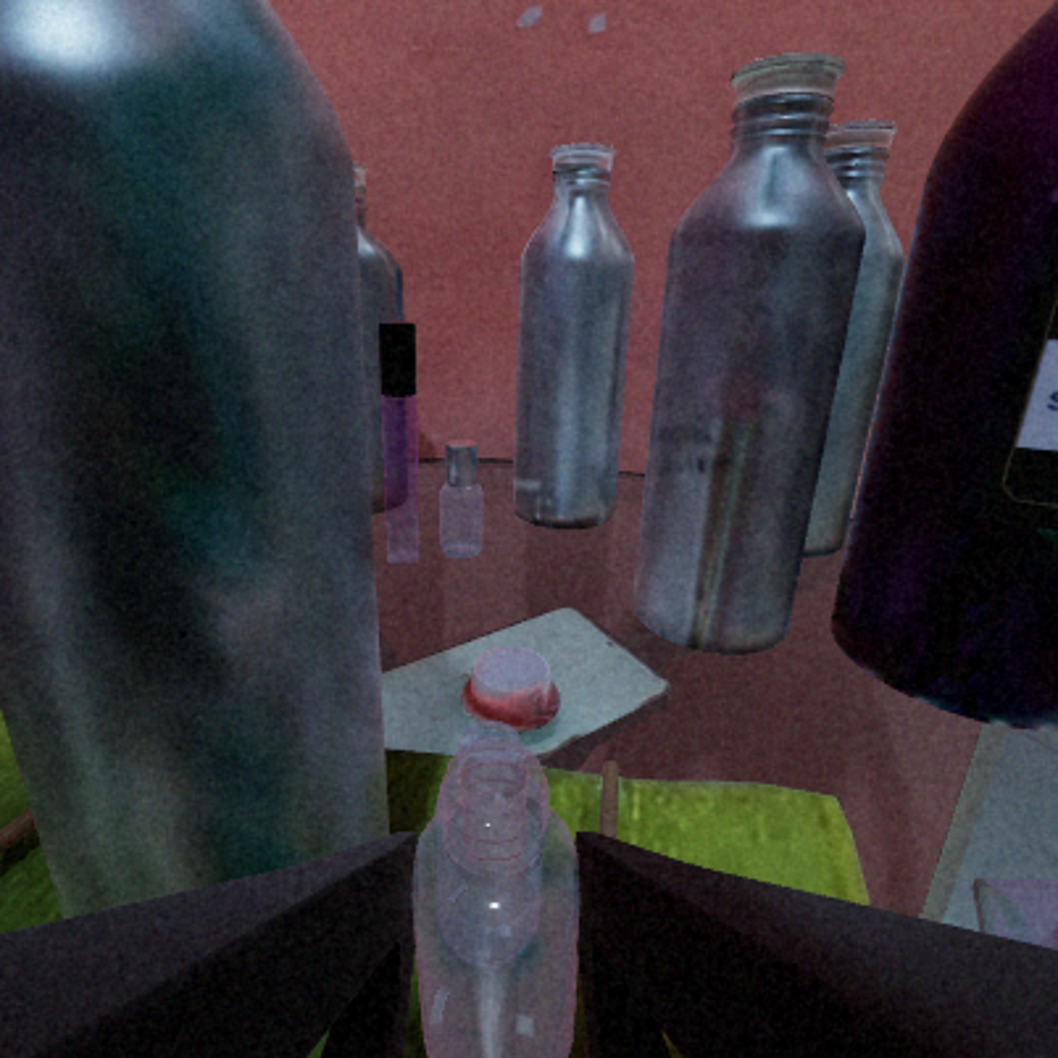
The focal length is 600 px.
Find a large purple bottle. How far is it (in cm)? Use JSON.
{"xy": [998, 577], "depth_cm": 19.4}
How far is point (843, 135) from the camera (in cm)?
28.6
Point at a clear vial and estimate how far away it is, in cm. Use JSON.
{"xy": [490, 914], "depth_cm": 7.2}
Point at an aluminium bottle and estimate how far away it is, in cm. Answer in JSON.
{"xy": [196, 246], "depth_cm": 7.0}
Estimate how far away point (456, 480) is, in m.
0.316
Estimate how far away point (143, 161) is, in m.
0.066
